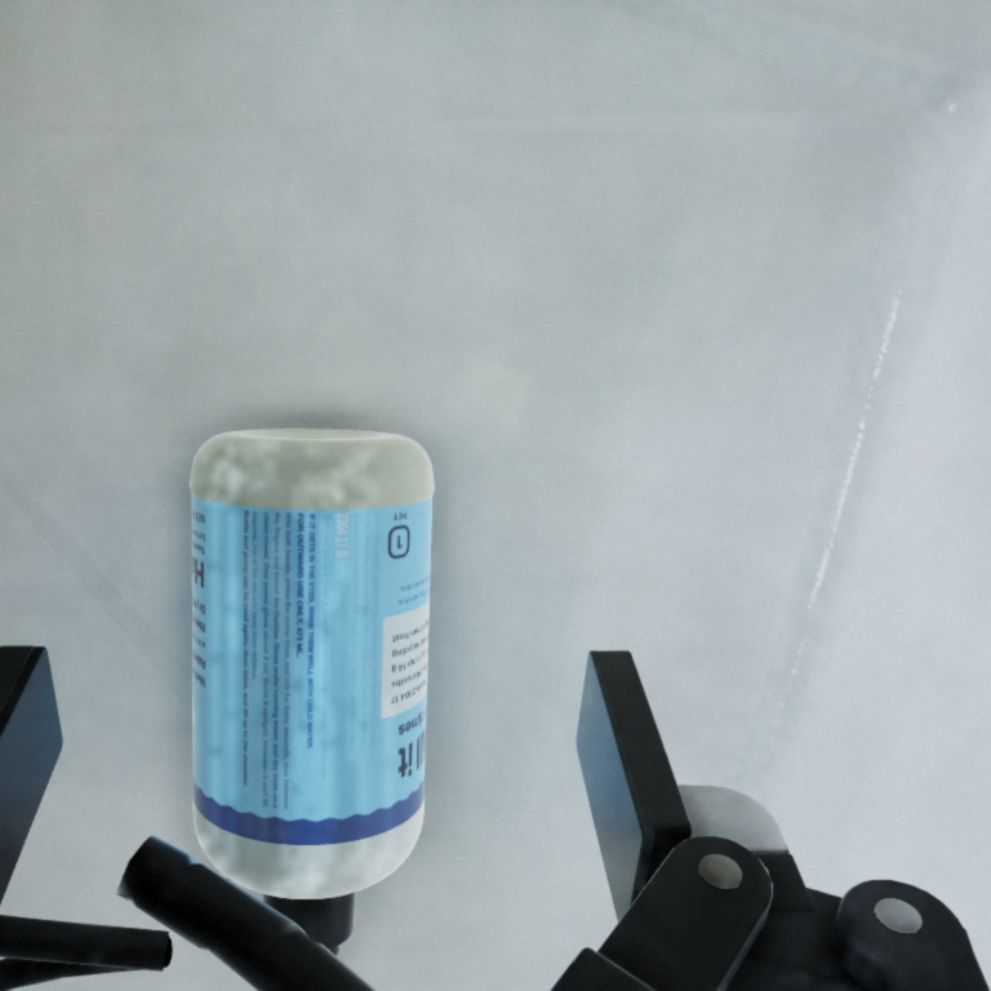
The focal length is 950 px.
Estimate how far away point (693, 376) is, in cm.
29.7
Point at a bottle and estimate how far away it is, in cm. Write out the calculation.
Pixel: (275, 763)
Edge pixels: (312, 430), (312, 899)
Size in pixels = 899 - 430 = 469 px
Physical size ≈ 12.1 cm
Depth = focal length · physical size / size in pixels = 950 · 12.1 / 469 = 24.5 cm
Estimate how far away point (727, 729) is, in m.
0.313
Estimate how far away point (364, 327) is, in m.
0.289
